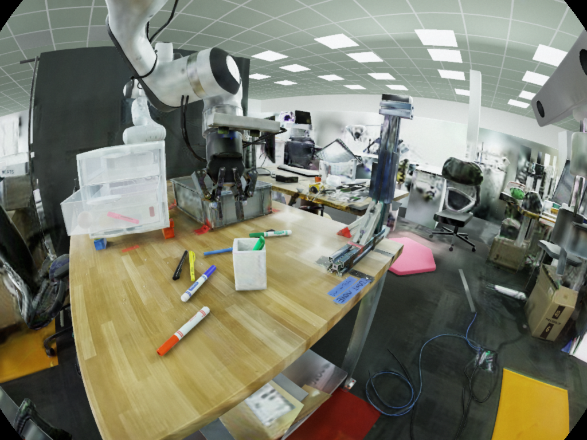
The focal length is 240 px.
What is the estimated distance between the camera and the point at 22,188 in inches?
31.74

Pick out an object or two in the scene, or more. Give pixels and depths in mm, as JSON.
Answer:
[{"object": "white container", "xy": [251, 270], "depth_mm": 486}]

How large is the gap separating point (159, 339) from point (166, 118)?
1565 millimetres

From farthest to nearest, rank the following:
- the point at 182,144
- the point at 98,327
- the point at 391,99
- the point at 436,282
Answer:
the point at 436,282, the point at 182,144, the point at 391,99, the point at 98,327

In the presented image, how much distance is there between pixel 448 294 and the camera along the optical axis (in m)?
1.620

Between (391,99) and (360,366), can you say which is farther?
(360,366)

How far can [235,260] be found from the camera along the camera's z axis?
0.471 meters

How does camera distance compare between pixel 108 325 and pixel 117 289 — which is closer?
pixel 108 325

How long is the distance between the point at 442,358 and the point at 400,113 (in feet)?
4.367

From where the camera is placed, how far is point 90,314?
34.7 centimetres

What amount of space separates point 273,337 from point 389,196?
1.667 ft

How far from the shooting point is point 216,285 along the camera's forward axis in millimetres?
510

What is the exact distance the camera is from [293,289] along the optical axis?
20.36 inches

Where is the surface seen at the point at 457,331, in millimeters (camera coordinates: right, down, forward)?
(1102, 748, 1230)

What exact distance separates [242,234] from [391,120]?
1.897 ft

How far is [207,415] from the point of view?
23.4 cm

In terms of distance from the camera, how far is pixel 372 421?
0.759 metres

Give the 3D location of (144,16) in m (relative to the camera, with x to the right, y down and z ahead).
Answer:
(-0.196, -0.267, 0.191)
